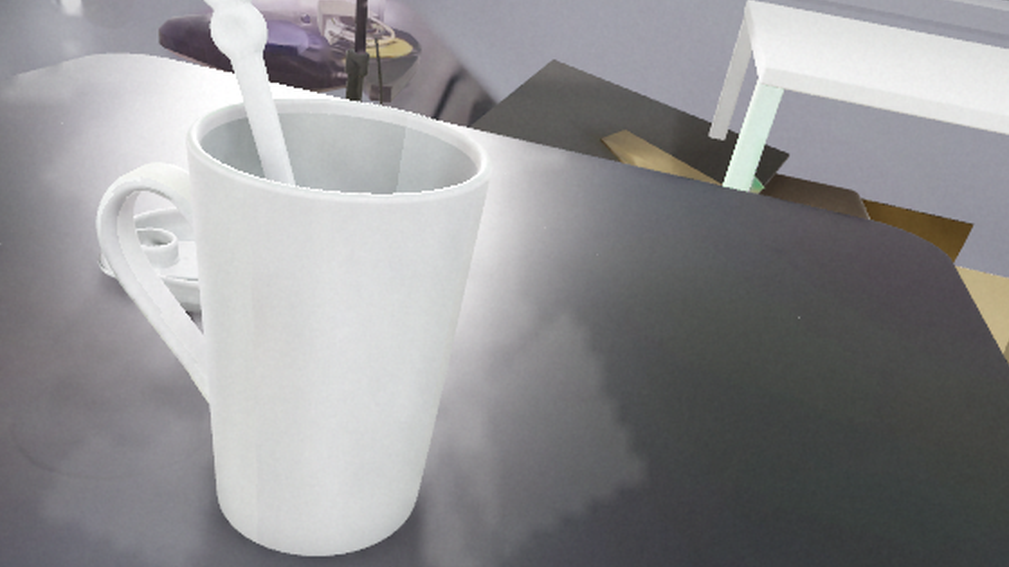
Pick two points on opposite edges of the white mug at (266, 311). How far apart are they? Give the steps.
Physical span: about 13.7 cm
Edge pixels: (222, 511), (315, 99)
Apparent span = sqrt((315 - 222)^2 + (511 - 99)^2) = 422 px
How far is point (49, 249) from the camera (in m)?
0.42
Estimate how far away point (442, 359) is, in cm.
25.8
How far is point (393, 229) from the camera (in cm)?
21.3
